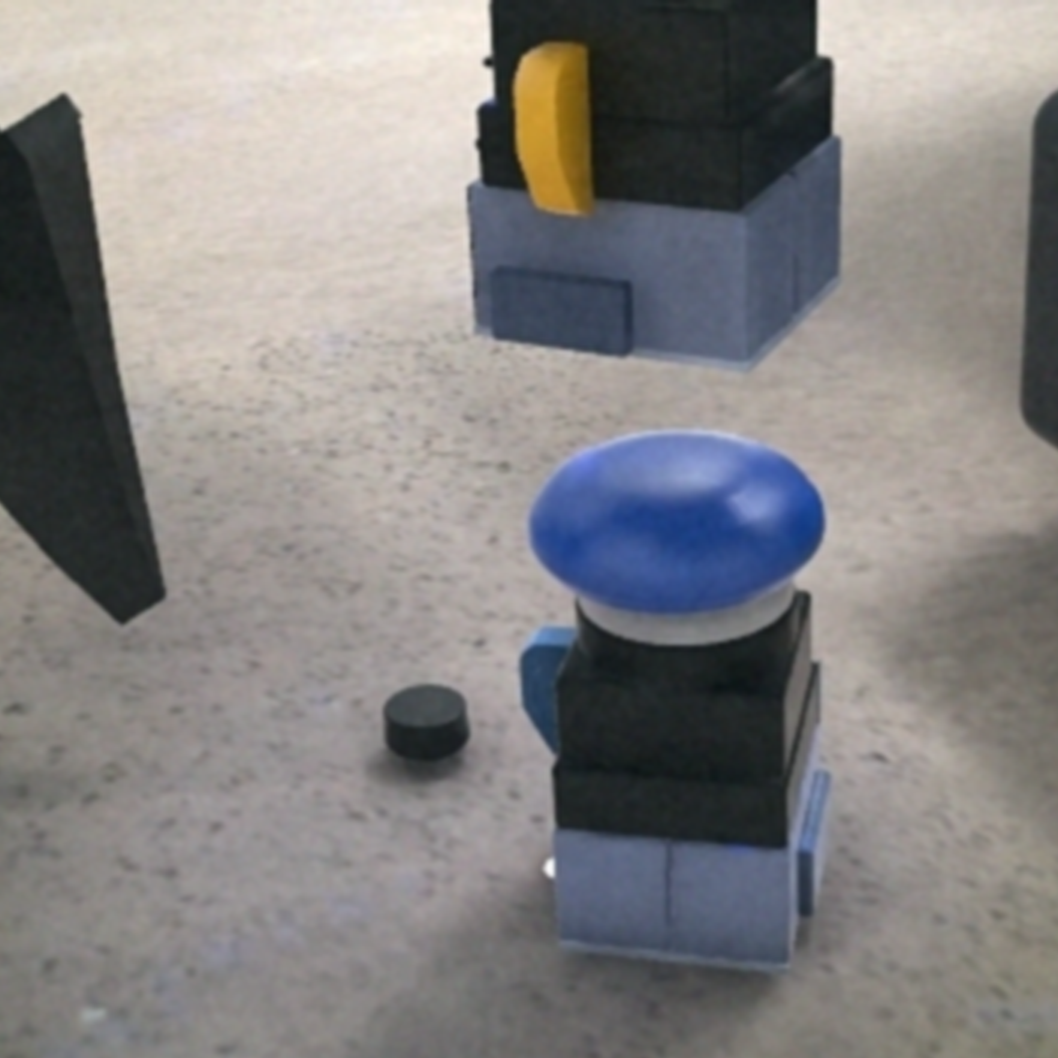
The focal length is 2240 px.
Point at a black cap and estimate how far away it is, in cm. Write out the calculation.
Position in the image: (435, 718)
Endpoints: (382, 723), (470, 723)
Size in the image = 470 − 382 = 88 px
Physical size ≈ 1.4 cm
Depth = focal length × physical size ÷ size in the image = 2240 × 1.4 ÷ 88 = 35.6 cm
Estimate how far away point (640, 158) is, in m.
0.269
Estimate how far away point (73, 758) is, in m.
0.384
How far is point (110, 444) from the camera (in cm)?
36.5
